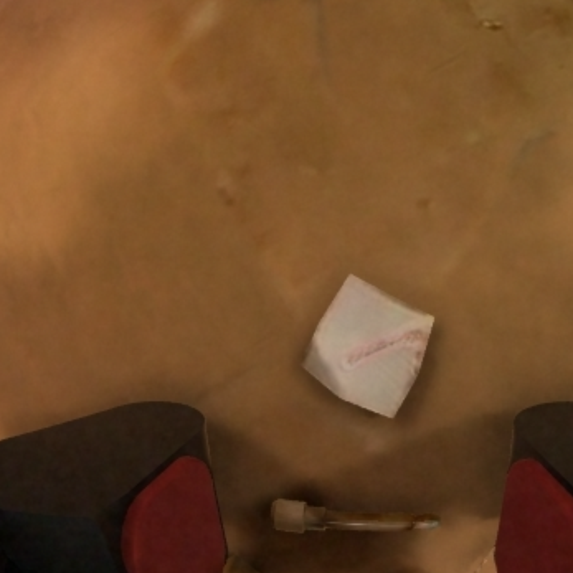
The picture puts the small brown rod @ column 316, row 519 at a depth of 8.6 centimeters.
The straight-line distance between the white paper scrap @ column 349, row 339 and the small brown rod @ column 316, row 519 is 4.6 centimeters.
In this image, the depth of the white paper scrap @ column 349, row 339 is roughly 8.5 centimeters.
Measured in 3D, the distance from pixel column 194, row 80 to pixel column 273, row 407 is 8.3 centimeters.
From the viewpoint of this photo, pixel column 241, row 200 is 9.0 centimeters away.
